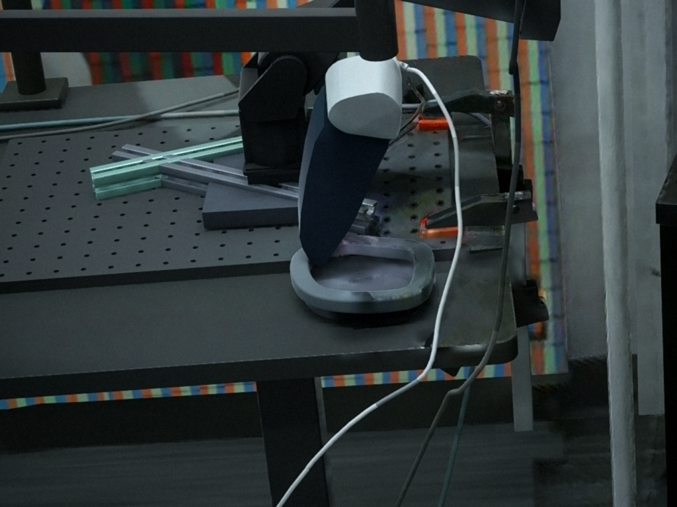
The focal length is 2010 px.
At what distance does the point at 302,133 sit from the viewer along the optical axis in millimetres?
1895

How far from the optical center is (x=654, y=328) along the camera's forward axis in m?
3.062

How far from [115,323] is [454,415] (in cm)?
144.3

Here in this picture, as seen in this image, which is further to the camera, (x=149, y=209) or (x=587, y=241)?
(x=587, y=241)

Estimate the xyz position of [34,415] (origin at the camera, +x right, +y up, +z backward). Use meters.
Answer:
(-0.482, -0.257, -3.190)

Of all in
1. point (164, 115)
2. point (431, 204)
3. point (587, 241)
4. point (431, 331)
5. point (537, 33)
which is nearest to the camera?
point (537, 33)

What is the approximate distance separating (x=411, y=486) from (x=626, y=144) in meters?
0.606

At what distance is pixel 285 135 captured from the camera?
1.887m

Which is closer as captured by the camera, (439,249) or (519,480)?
(439,249)

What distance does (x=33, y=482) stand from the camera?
3.137 metres

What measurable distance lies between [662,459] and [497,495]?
0.850ft

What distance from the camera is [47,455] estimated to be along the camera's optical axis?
3.200 metres

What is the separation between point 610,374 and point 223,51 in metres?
1.302

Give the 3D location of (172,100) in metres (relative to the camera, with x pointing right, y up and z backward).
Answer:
(-0.180, 0.166, -2.185)

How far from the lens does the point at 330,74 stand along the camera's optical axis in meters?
1.746

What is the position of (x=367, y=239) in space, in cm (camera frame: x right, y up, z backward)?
(2.6, 1.2, -181.7)

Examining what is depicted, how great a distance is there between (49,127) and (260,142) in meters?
0.353

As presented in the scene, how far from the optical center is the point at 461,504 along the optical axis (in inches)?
117.32

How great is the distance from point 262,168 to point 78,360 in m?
0.285

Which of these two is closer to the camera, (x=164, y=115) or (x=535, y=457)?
(x=164, y=115)

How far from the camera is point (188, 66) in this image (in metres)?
2.843

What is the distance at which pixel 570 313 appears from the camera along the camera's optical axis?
3067mm

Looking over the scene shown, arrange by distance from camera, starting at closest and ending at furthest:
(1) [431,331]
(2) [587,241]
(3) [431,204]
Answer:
(1) [431,331], (3) [431,204], (2) [587,241]
